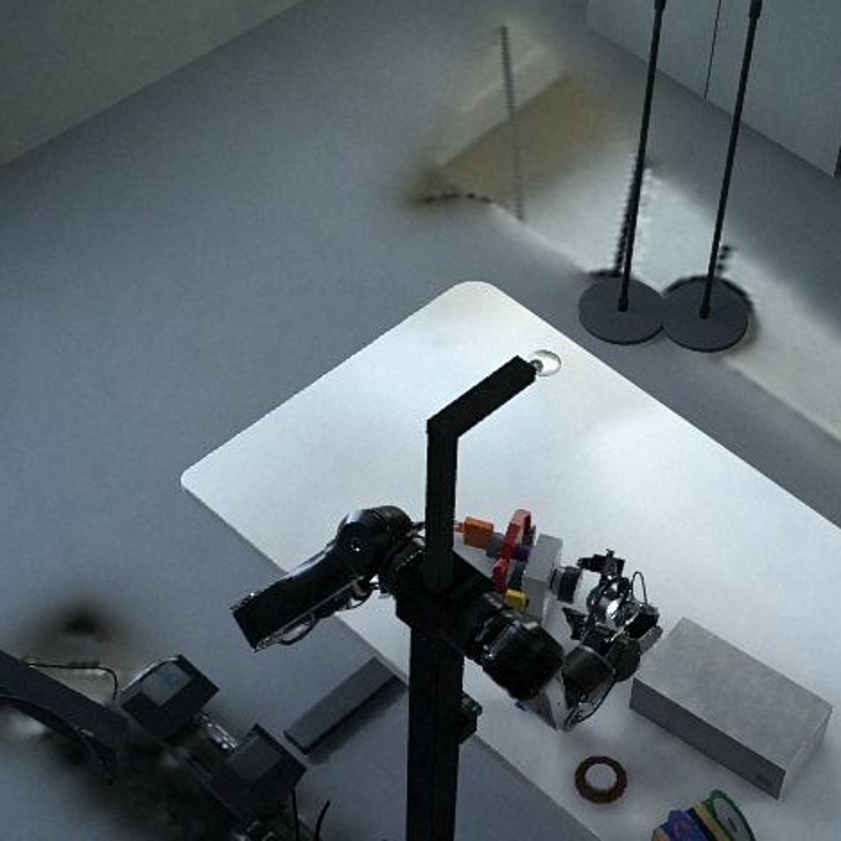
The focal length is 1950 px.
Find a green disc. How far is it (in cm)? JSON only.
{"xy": [741, 832], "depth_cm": 301.0}
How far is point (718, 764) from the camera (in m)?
3.182
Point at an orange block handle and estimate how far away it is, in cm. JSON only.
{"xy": [472, 537], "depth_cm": 327.6}
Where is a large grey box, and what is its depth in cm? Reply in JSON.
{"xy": [721, 700], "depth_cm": 315.1}
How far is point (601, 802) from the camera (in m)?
3.115
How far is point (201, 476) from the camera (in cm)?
350.9
